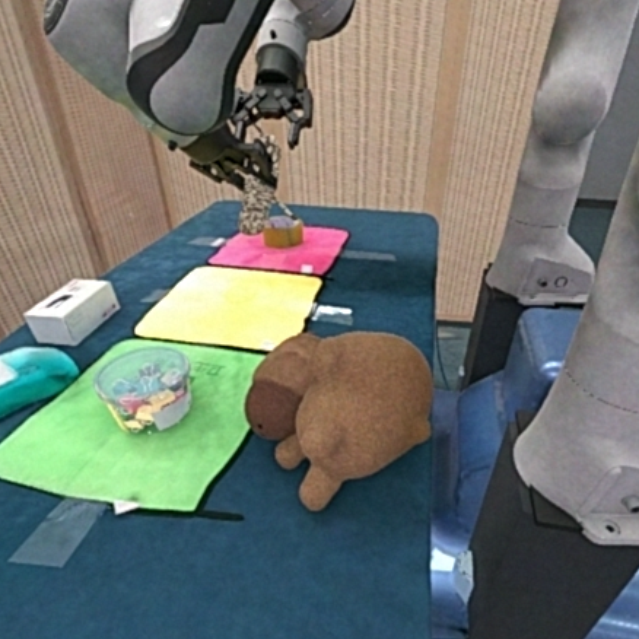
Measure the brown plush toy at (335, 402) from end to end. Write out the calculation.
Actual span ~ 18.8 cm
Opposite edges: (280, 439), (417, 348)
Apparent span = sqrt((417 - 280)**2 + (439 - 348)**2) = 164 px
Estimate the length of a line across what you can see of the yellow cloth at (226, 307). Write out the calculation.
Actual span ~ 41.4 cm
Opposite edges: (141, 299), (352, 320)
Apparent span = sqrt((352 - 141)**2 + (320 - 299)**2) = 212 px
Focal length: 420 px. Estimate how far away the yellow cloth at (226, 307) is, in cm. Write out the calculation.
Distance = focal length * actual span / apparent span = 420 * 41.4 / 212 = 82.0 cm
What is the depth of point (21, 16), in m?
1.14
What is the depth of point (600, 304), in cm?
36.8
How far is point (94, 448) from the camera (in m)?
0.51
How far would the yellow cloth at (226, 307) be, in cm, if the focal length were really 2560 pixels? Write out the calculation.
Distance = focal length * actual span / apparent span = 2560 * 41.4 / 212 = 499.9 cm
